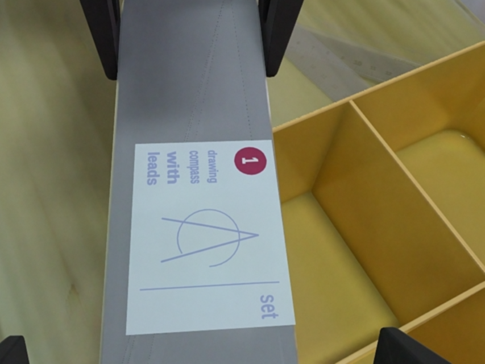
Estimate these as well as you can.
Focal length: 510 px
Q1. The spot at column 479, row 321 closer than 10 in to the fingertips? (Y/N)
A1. Y.

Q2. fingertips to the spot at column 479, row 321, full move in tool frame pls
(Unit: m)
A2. Right 0.107 m, then down 0.052 m, then forward 0.064 m.

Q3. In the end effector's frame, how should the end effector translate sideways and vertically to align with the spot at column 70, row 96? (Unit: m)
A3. Left 0.072 m, then down 0.014 m.

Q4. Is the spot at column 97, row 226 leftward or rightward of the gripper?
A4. Left.

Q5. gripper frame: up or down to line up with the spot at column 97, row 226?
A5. Down.

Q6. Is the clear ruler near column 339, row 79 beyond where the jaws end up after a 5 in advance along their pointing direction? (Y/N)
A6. Y.

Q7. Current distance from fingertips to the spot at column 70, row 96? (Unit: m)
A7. Approx. 0.239 m.

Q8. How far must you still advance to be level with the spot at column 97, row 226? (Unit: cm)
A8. Approx. 15.5 cm.

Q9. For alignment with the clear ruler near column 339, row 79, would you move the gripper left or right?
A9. Right.

